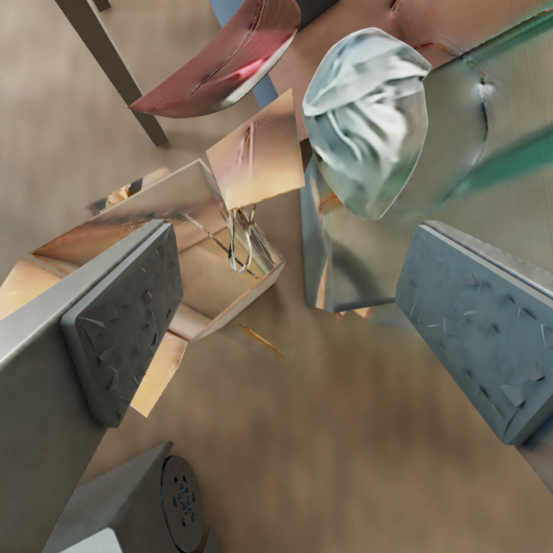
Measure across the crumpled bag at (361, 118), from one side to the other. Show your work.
Physical size ≈ 16.0 cm
Opposite edges: (306, 91), (422, 149)
Apparent size = √((422 - 306)² + (149 - 91)²) = 130 px
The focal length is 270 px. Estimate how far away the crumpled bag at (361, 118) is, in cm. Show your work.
Depth = focal length · physical size / apparent size = 270 · 16.0 / 130 = 33.2 cm
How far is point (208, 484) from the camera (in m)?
0.724
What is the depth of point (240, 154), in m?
0.408
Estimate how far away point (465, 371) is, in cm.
5.2
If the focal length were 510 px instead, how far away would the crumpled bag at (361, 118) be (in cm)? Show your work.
Depth = focal length · physical size / apparent size = 510 · 16.0 / 130 = 62.8 cm
